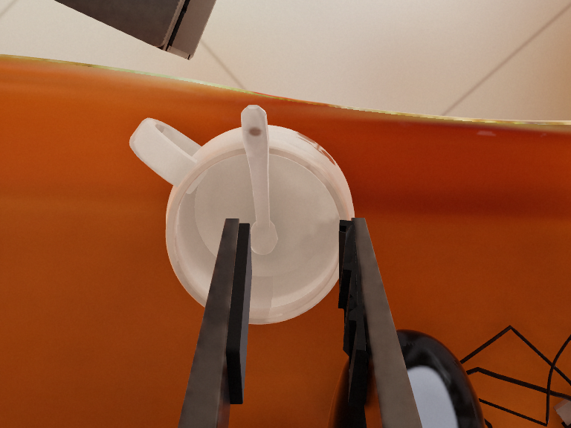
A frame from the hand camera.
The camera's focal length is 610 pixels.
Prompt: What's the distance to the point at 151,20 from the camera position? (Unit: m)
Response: 0.522 metres.

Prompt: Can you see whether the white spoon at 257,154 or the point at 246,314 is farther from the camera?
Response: The white spoon at 257,154.

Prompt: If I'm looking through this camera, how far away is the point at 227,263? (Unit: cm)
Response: 15.4 centimetres.

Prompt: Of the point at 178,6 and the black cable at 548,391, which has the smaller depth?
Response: The black cable at 548,391.

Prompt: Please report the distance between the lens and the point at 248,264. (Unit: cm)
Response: 16.4 centimetres.

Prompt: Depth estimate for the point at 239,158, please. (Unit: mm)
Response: 320 millimetres.

